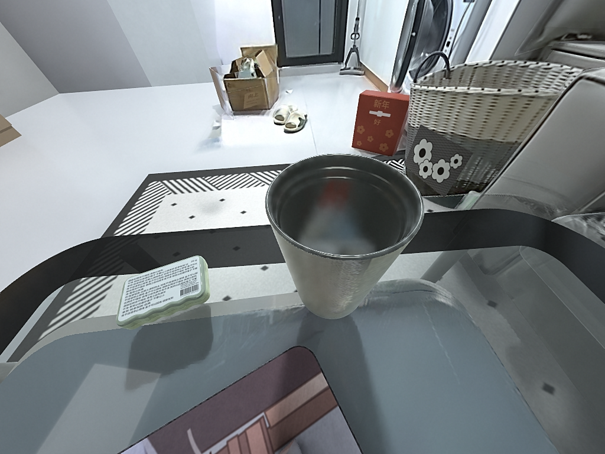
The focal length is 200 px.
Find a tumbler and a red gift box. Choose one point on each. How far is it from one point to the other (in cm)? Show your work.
Tumbler: at (312, 192), depth ≈ 15.7 cm
Red gift box: at (384, 120), depth ≈ 106.2 cm
Difference in the image plane ≈ 67.9 cm
Depth difference = 106.2 - 15.7 = 90.5 cm
Distance = sqrt(difference in the image plane^2 + depth difference^2) = sqrt(67.9^2 + 90.5^2) = 113.1 cm
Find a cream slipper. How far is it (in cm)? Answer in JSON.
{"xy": [301, 118], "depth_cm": 152.4}
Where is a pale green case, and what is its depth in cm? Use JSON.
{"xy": [171, 284], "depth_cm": 20.4}
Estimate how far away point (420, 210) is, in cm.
10.4
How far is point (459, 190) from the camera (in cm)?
79.7
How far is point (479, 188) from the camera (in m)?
0.763
